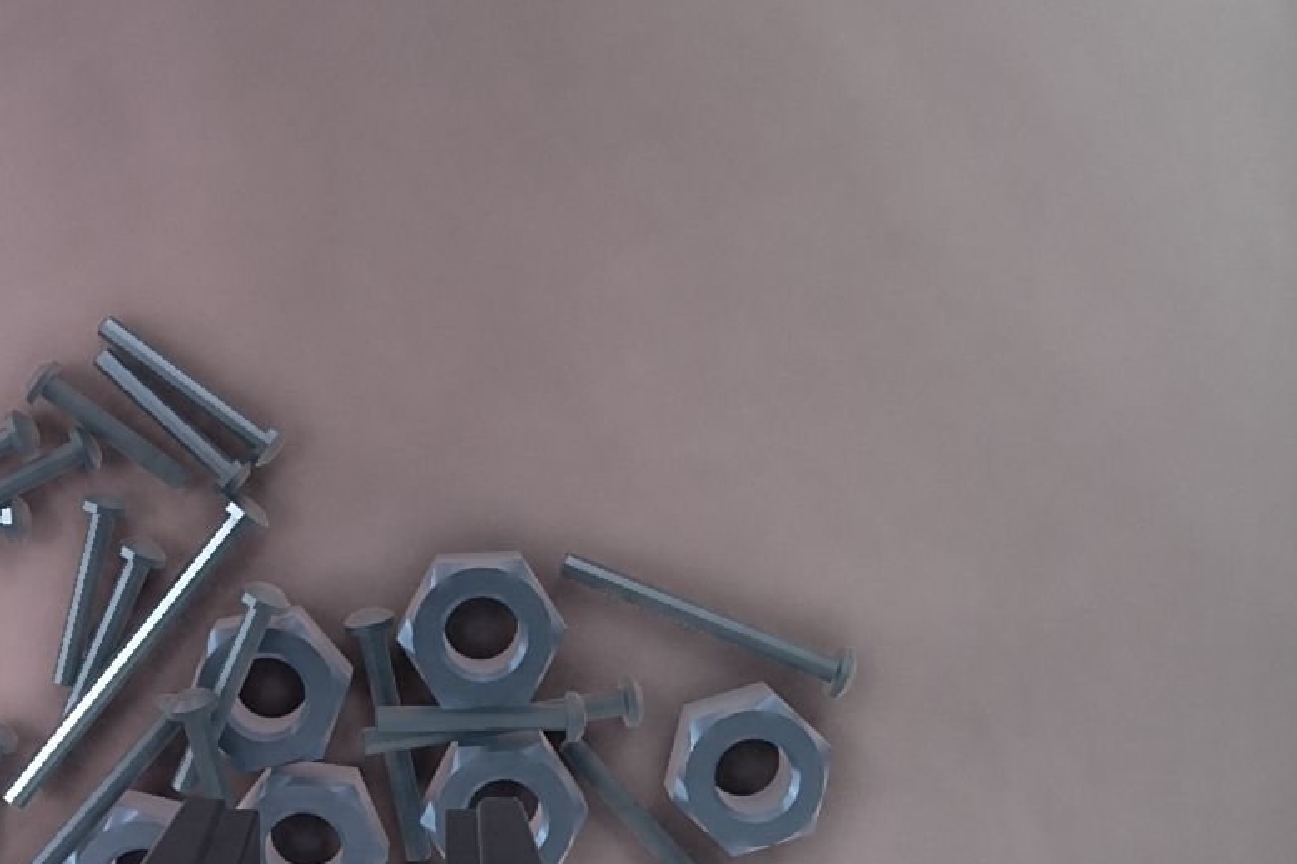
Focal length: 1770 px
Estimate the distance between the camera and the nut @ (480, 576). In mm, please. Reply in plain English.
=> 211 millimetres, roughly.
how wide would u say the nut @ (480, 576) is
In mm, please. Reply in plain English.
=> About 18 millimetres across.
